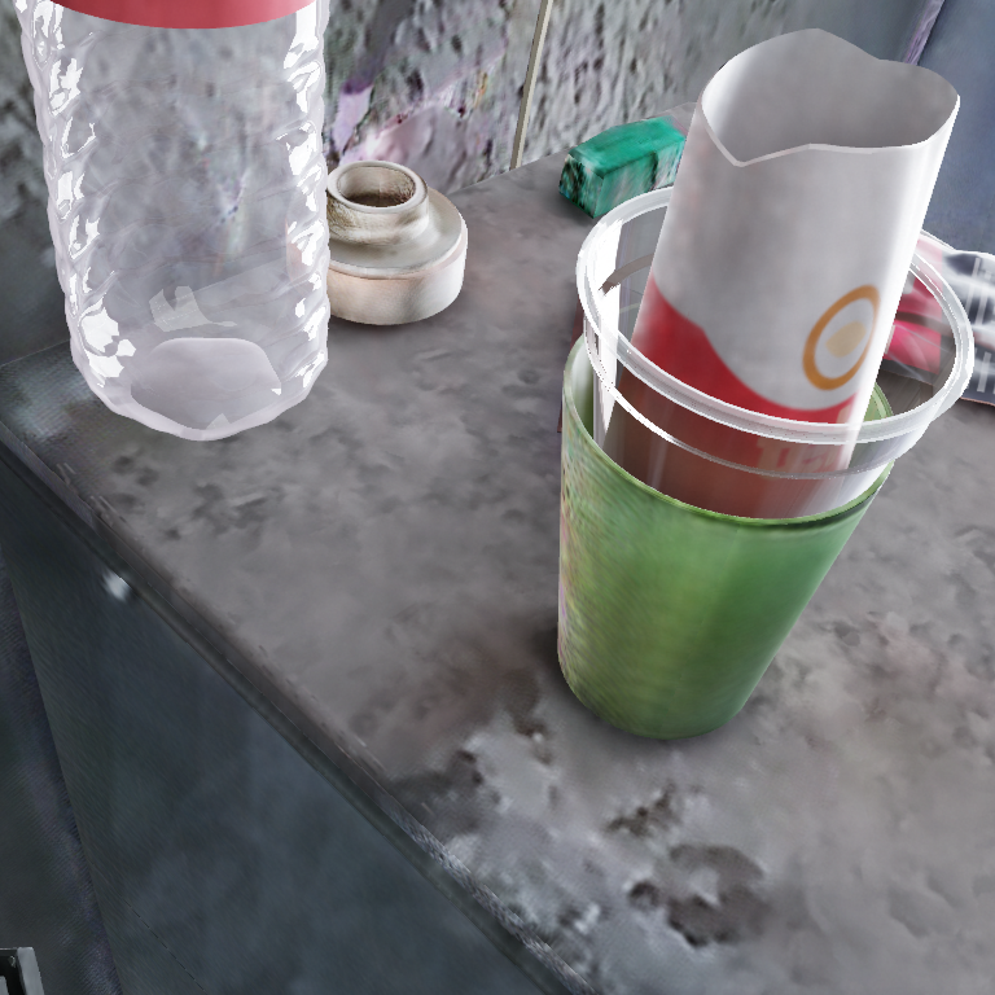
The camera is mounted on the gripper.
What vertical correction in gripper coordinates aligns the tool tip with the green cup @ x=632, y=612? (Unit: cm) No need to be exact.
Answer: down: 5 centimeters
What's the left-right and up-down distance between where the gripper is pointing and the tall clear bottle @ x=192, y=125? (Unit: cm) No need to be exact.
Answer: left: 9 centimeters / up: 4 centimeters
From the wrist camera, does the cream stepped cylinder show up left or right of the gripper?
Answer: left
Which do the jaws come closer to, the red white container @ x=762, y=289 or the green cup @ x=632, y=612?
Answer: the red white container
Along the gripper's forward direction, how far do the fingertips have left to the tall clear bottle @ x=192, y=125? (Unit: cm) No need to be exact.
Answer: 19 centimeters
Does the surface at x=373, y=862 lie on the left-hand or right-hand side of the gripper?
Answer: left
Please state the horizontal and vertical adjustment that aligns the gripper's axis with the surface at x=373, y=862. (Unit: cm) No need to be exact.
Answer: left: 6 centimeters / down: 12 centimeters
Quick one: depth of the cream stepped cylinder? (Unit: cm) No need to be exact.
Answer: 35 centimeters
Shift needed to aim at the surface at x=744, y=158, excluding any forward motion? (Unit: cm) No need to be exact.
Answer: right: 2 centimeters / up: 4 centimeters
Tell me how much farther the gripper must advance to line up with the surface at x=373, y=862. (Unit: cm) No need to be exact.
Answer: 15 centimeters
